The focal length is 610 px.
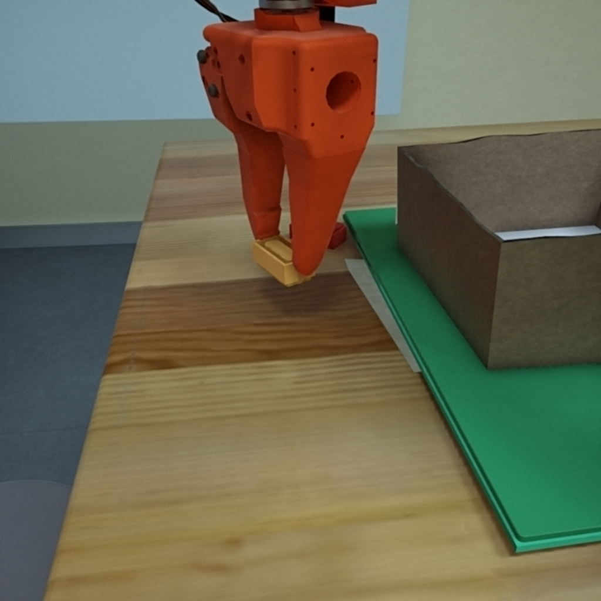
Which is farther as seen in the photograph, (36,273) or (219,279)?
(36,273)

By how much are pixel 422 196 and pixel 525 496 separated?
0.146 meters

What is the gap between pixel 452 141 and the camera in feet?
1.793

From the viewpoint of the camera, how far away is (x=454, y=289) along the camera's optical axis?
25.7cm

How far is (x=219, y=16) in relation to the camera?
25.0 centimetres

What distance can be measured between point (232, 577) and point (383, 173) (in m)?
0.361

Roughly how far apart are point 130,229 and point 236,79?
1982mm

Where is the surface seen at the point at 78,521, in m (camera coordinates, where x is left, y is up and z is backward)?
(0.069, -0.069, -0.190)

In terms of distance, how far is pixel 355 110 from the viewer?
21.1 centimetres

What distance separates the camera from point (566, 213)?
0.337m

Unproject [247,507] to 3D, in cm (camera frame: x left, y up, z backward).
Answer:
(1.7, -6.6, -19.3)

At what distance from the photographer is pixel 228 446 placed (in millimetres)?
217

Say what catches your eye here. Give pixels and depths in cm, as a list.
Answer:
- yellow toy brick (265,250): 27.4 cm
- green board (545,478): 18.6 cm

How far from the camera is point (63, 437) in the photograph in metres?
1.267

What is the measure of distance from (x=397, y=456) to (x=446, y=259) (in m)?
0.092

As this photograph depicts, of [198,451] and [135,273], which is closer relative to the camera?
[198,451]

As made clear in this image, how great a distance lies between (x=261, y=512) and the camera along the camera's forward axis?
0.191 m

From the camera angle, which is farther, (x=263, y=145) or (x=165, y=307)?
(x=165, y=307)
